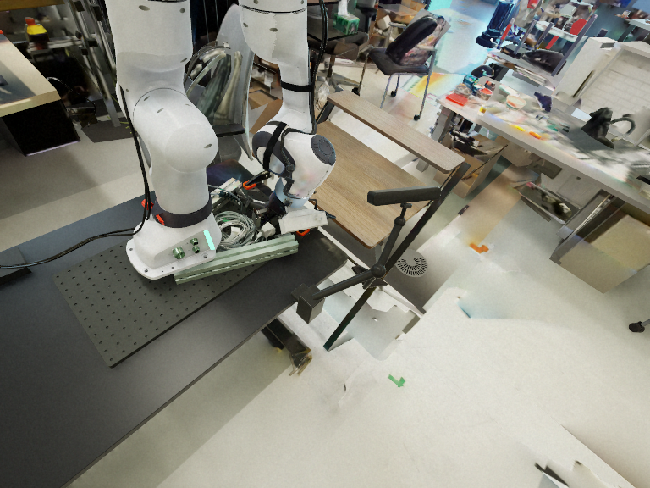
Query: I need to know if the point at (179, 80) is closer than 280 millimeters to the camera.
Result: No
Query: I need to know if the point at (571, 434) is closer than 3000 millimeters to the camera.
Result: Yes
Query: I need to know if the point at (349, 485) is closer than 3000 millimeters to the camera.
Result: Yes
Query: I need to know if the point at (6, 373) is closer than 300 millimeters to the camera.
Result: No
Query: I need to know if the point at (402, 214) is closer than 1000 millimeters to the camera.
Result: Yes
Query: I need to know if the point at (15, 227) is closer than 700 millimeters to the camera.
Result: No
